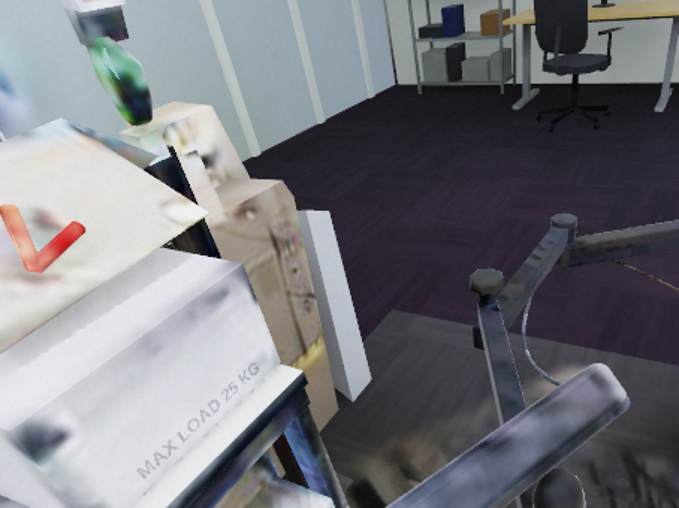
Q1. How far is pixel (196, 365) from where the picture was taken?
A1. I'd say 66.1 cm.

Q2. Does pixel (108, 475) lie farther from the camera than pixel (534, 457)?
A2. yes

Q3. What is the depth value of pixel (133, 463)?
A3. Depth: 60.2 cm.

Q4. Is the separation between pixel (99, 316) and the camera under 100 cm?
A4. yes

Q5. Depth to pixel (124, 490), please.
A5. Approximately 59.5 cm.

